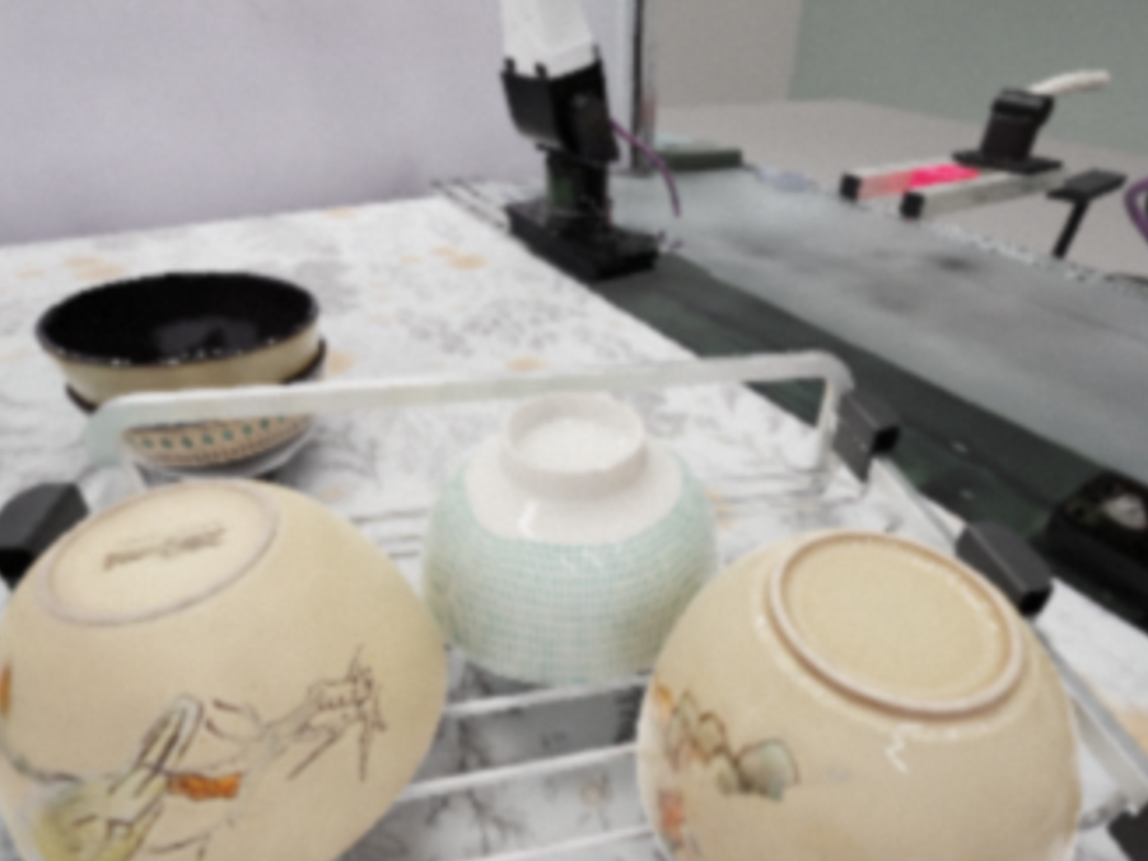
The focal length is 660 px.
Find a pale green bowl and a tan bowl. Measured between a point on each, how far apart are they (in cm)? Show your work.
Pale green bowl: at (533, 537), depth ~ 19.9 cm
Tan bowl: at (887, 803), depth ~ 12.9 cm
Difference in the image plane ~ 9.3 cm
Depth difference = 19.9 - 12.9 = 7.0 cm
Distance = sqrt(difference in the image plane**2 + depth difference**2) = sqrt(9.3**2 + 7.0**2) = 11.6 cm
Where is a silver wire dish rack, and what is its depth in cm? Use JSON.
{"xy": [36, 516], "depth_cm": 19.8}
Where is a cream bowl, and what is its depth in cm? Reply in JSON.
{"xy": [187, 642], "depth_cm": 14.1}
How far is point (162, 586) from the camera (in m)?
0.149
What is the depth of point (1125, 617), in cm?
30.7
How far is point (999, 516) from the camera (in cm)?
36.3
